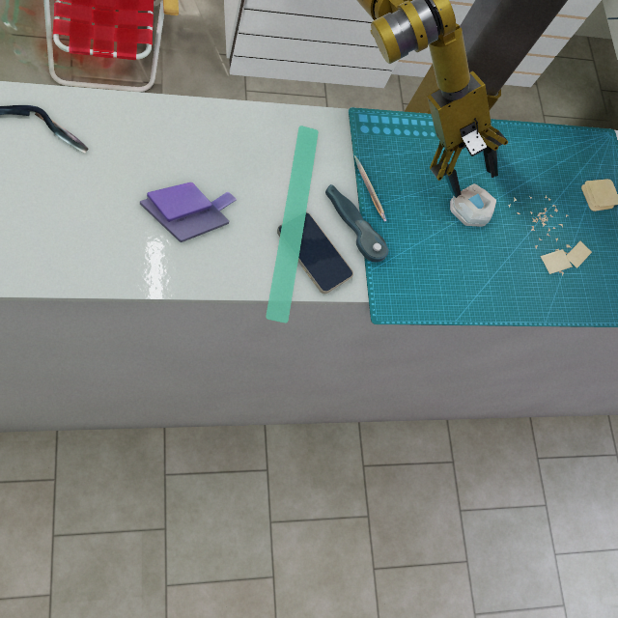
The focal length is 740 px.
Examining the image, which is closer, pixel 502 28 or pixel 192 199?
pixel 192 199

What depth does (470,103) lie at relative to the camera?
45.91 inches

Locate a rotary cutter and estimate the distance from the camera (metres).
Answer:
(366,238), 1.337 metres

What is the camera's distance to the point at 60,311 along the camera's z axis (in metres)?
1.248

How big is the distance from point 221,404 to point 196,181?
2.660 feet

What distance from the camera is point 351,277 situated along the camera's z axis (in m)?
1.315

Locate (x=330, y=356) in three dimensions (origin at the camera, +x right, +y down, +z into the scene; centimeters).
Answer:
(4.8, 10.5, 162.9)

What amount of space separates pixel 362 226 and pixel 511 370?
0.732 metres

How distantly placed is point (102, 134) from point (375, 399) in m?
1.083

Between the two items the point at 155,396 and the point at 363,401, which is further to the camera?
the point at 363,401

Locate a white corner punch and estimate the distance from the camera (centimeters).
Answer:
(476,199), 141.3 centimeters

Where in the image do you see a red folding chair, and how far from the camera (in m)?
(103,27), 2.392 m

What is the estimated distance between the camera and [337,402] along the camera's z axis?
2.059 m

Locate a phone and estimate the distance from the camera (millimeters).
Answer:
[314,242], 1322 millimeters

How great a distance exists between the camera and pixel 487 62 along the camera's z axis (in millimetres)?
1865

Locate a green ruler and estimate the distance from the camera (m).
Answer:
(281,267), 1.287 m

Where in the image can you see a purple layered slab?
(185,210)

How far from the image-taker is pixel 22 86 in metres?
1.307

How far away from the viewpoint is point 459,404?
2.208 meters

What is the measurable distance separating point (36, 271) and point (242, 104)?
0.498m

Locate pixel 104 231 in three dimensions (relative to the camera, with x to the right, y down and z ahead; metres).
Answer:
(-0.343, -0.131, 1.248)

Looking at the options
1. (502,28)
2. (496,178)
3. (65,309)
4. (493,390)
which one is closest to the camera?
(65,309)

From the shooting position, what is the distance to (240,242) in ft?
4.265
